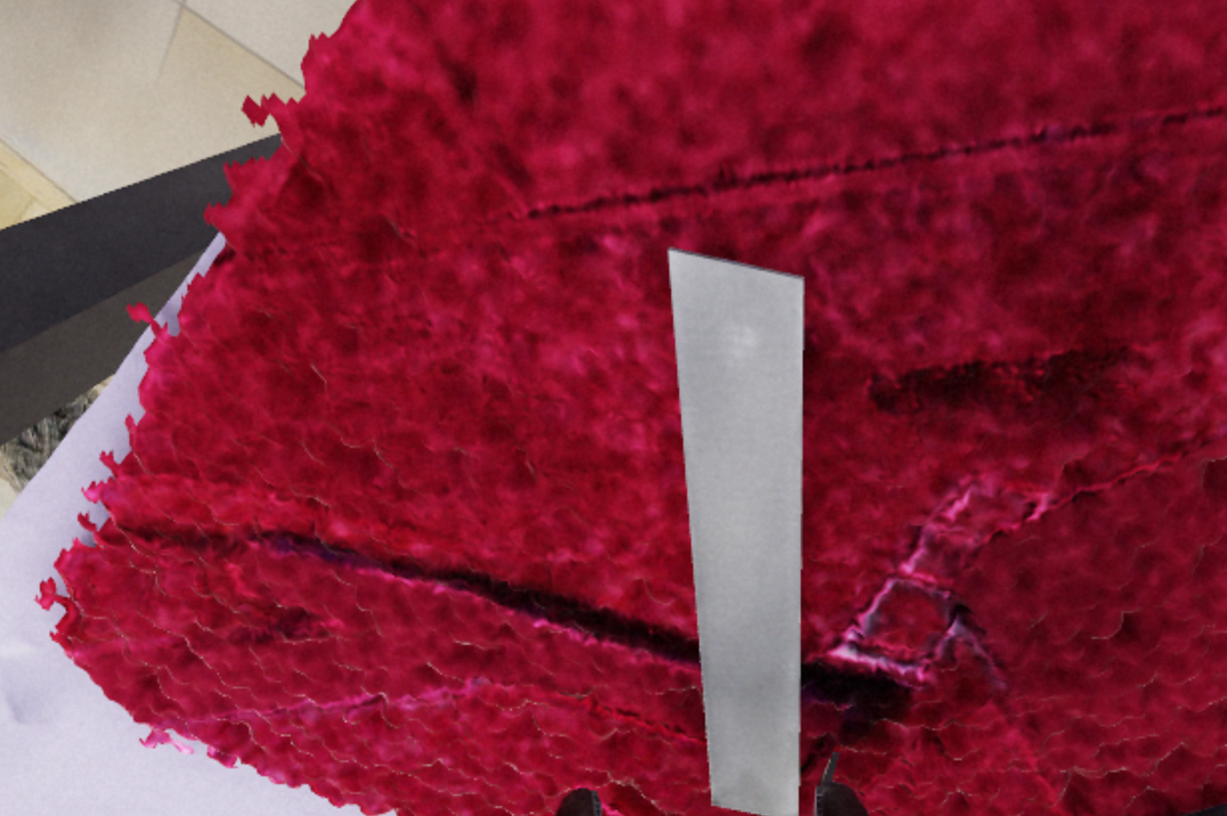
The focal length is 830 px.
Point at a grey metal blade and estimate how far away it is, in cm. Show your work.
Pixel: (743, 395)
Edge pixels: (691, 537), (800, 529)
Size in pixels = √((800 - 691)² + (537 - 529)²) = 109 px
Real size ≈ 1.5 cm
Distance from the camera = focal length × real size / size in pixels = 830 × 1.5 / 109 = 11.4 cm
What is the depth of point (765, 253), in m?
0.100
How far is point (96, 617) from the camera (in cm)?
13.2
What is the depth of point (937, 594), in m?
0.127
